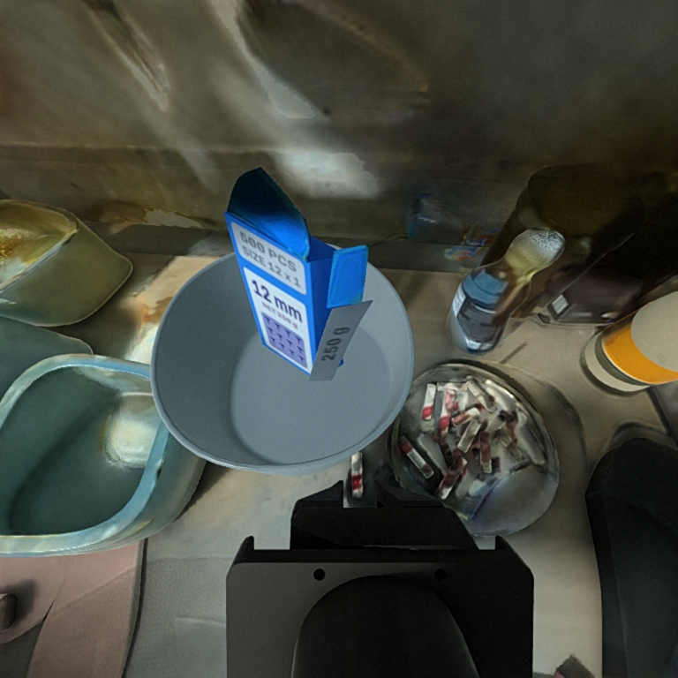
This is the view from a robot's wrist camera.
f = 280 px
By my estimate, the bottle located at (x=508, y=281) is 7.3 inches from the camera.
The direct distance between the spot at (x=455, y=521) and the stubs located at (x=459, y=464) works out to 3.7 inches.
The photo places the stubs located at (x=459, y=464) at a depth of 7.7 inches.
The spot at (x=469, y=438) sits 8.0 inches from the camera.
The spot at (x=455, y=521) lies at roughly 4.4 inches from the camera.
